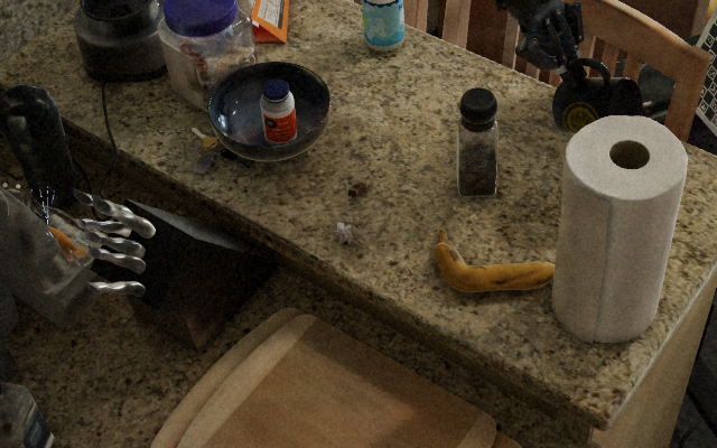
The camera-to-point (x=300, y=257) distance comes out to five feet.
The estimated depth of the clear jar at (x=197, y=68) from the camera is six feet.
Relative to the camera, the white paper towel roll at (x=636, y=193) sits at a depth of four feet.
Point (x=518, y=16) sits five feet from the camera.
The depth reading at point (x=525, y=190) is five feet.
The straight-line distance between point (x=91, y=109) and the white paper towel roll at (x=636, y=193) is three feet.
